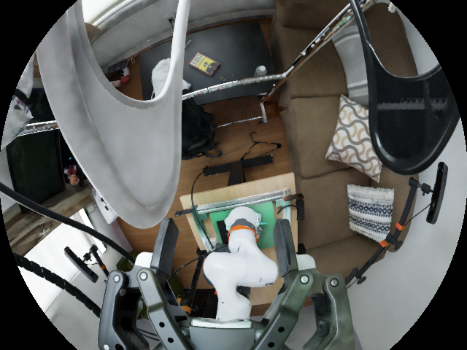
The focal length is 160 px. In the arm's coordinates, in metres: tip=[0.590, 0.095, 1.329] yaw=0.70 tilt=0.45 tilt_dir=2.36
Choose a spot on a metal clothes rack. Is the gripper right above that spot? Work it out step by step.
Metal clothes rack: pixel (324, 34)
Spot straight below the gripper: (238, 133)
Gap right in the picture ≈ 0.178 m
Gap up in the picture ≈ 0.270 m
Picture right, in the arm's axes = (cos(yaw), sin(yaw)) = (cos(0.70), sin(0.70)) = (0.765, 0.644)
Picture up, in the arm's axes = (-sin(yaw), cos(yaw)) = (-0.644, 0.765)
Move = gap right × picture right + gap up × picture up = 0.178 × (0.765, 0.644) + 0.270 × (-0.644, 0.765) = (-0.038, 0.321) m
New position = tip + move = (0.590, 0.095) + (-0.038, 0.321) = (0.552, 0.416) m
Distance to move = √((-0.038)² + 0.321²) = 0.323 m
Lined up (within 0.02 m)? 0.323 ≥ 0.02, so no
